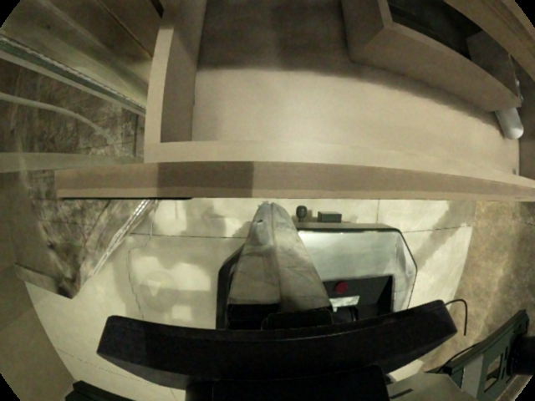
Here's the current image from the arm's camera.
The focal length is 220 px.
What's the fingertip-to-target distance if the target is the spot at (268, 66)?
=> ~27.6 centimeters
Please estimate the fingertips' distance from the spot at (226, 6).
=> ~38.6 centimeters
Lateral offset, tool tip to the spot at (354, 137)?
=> 14.9 centimeters right
